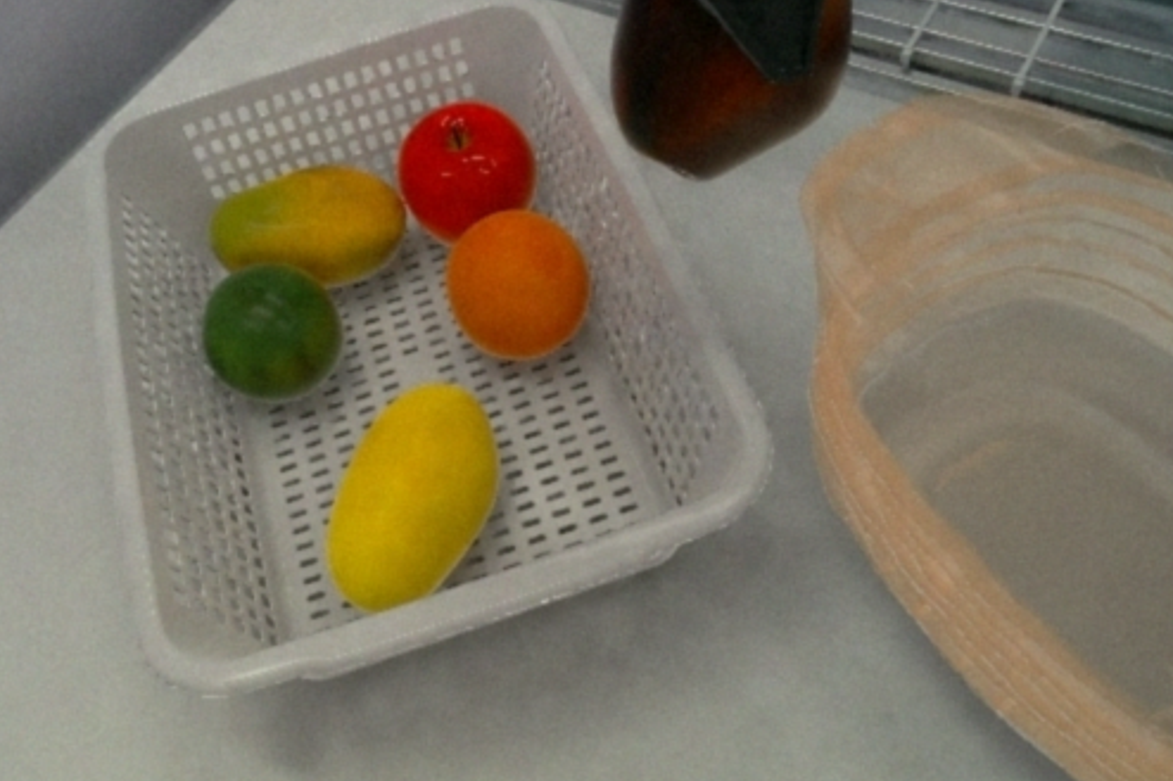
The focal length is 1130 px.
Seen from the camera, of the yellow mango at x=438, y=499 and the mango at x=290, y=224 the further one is the mango.
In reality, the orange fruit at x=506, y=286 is 2.9 inches wide.
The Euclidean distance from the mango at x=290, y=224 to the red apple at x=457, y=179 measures 3.7 inches.
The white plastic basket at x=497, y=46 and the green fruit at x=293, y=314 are 7.8 inches apart.
